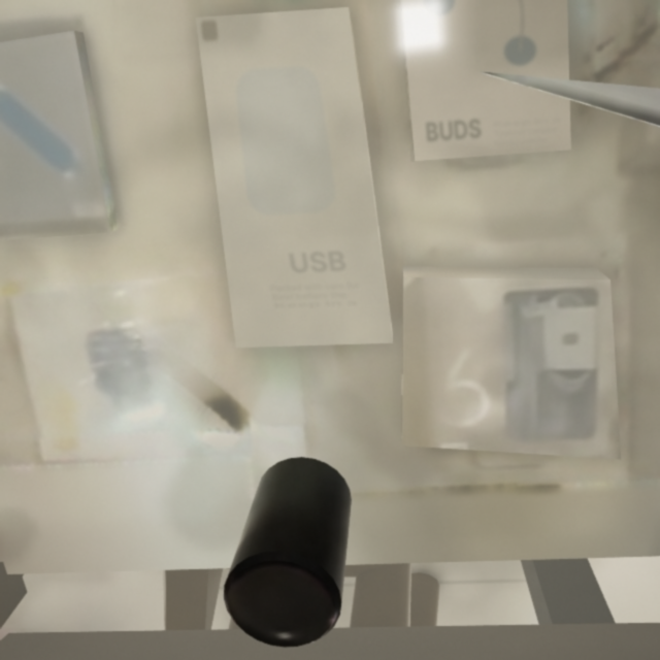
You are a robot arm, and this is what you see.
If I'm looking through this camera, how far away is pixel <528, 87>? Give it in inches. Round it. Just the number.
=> 4
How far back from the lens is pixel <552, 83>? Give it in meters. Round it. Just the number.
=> 0.10
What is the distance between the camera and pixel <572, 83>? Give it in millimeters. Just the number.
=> 102
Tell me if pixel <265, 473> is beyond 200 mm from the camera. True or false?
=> false
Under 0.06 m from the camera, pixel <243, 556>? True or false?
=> false
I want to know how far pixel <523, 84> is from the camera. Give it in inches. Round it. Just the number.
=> 4
